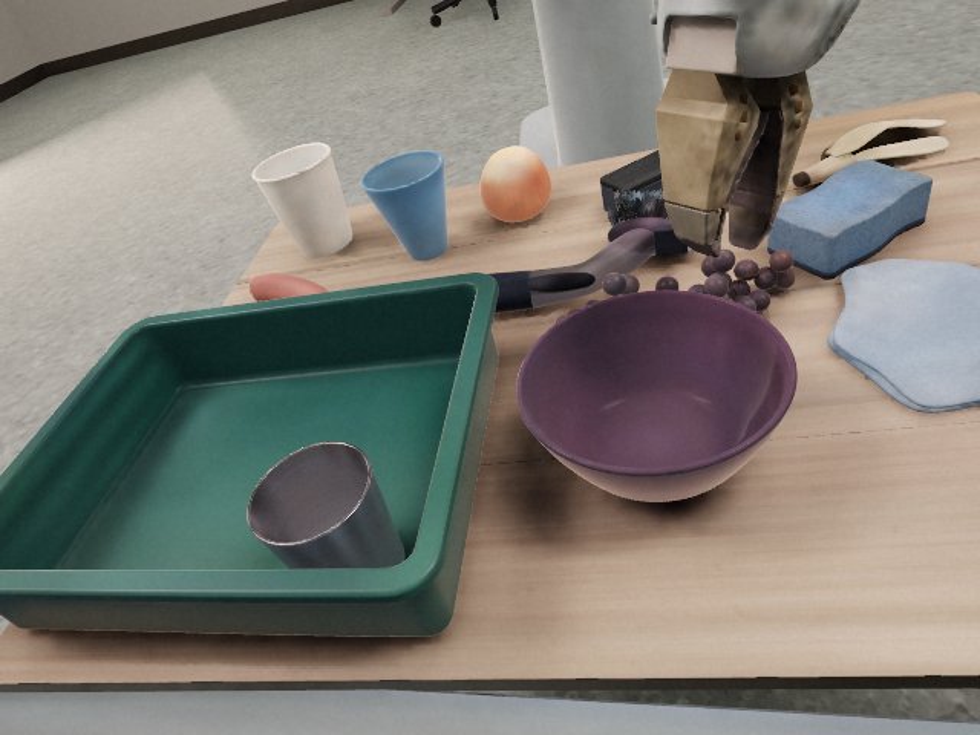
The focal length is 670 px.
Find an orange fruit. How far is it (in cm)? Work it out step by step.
Location: (516, 175)
Endpoints: (502, 148), (526, 220)
Size in the image = √((526 - 502)² + (220 - 148)²) = 76 px
Physical size ≈ 7.8 cm
Distance = focal length · physical size / size in the image = 670 · 7.8 / 76 = 68.8 cm
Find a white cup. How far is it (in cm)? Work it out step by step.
Location: (294, 192)
Endpoints: (287, 149), (317, 257)
Size in the image = √((317 - 287)² + (257 - 149)²) = 112 px
Physical size ≈ 12.3 cm
Distance = focal length · physical size / size in the image = 670 · 12.3 / 112 = 73.6 cm
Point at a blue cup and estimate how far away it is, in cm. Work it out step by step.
Location: (417, 201)
Endpoints: (401, 153), (407, 254)
Size in the image = √((407 - 401)² + (254 - 153)²) = 101 px
Physical size ≈ 10.2 cm
Distance = focal length · physical size / size in the image = 670 · 10.2 / 101 = 67.7 cm
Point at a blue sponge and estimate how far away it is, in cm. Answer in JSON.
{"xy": [812, 224], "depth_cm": 51.1}
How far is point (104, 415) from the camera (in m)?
0.53
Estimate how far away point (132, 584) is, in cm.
35.6
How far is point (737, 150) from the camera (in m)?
0.34
